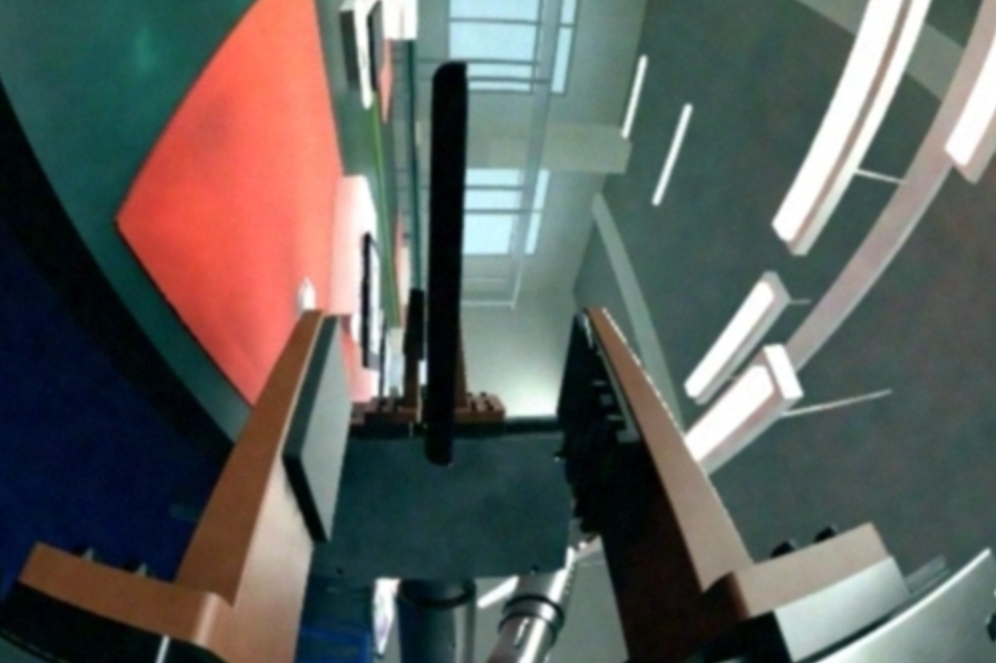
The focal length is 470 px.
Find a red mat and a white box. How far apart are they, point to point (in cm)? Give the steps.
Red mat: pixel (257, 212), depth ≈ 29.9 cm
White box: pixel (359, 214), depth ≈ 54.8 cm
Difference across the image ≈ 4.9 cm
Depth difference = 54.8 - 29.9 = 24.9 cm
Total distance = sqrt(difference across the image^2 + depth difference^2) = sqrt(4.9^2 + 24.9^2) = 25.4 cm
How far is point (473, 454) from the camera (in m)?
0.224
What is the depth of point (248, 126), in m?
0.273
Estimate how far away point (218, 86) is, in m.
0.224
